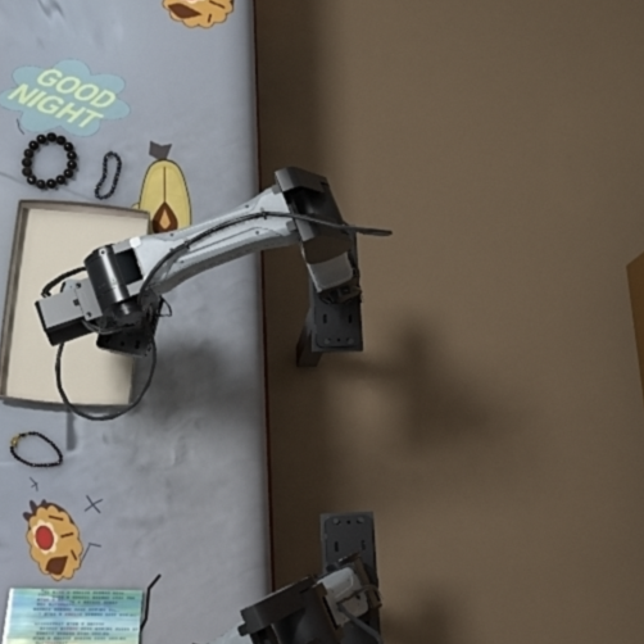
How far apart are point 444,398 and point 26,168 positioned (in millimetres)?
991

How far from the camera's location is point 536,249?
2241mm

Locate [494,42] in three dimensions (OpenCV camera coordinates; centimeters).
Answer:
(40.8, -65.9, 236.2)

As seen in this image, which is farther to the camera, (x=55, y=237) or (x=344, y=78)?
(x=344, y=78)

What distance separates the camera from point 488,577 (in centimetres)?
204.8

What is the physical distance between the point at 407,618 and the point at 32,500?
33.89 inches

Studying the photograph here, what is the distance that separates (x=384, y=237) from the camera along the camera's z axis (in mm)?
2210

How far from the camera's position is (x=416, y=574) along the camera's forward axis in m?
2.036

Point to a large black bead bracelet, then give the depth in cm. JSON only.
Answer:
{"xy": [27, 163], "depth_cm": 157.1}

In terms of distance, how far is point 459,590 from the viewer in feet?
6.680

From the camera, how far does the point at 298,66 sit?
2293 millimetres

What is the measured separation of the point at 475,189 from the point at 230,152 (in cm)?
79.7

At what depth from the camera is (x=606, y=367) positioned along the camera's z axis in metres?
2.187

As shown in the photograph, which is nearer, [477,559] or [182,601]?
[182,601]

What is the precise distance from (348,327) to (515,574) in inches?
30.23

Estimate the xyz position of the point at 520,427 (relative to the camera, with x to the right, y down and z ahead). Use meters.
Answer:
(0.421, 0.225, 2.134)

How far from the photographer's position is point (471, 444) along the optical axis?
83.22 inches
